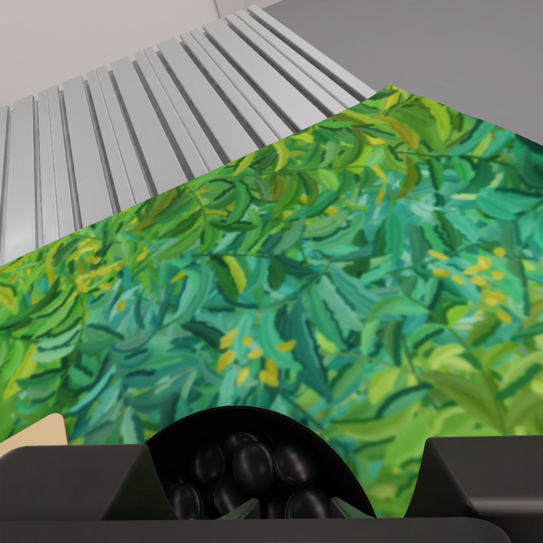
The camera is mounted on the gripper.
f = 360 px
Does the camera see pixel [440, 139] at a greater distance than pixel [318, 444]?
Answer:
Yep.
I want to know how far pixel [20, 324] is from the camera. Give it in centimetres.
Answer:
Somewhere near 29.3cm.
In terms of distance to the camera, which is greater: pixel [367, 493] or pixel [166, 150]?
Answer:
It would be pixel [166, 150].
